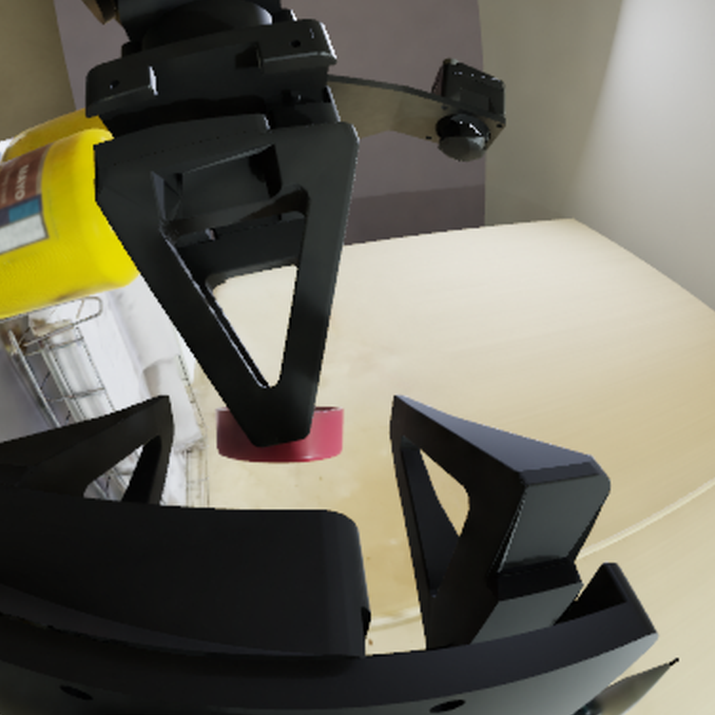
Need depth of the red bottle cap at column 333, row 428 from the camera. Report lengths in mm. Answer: Depth: 120 millimeters.
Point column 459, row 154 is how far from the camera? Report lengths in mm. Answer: About 146 millimeters from the camera.
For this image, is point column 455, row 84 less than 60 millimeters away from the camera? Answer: no
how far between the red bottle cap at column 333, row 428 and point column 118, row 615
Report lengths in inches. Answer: Roughly 3.3 inches in a straight line.
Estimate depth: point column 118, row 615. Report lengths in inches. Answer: Estimated at 1.5 inches.
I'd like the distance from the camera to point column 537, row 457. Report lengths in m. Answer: It's 0.072 meters away.
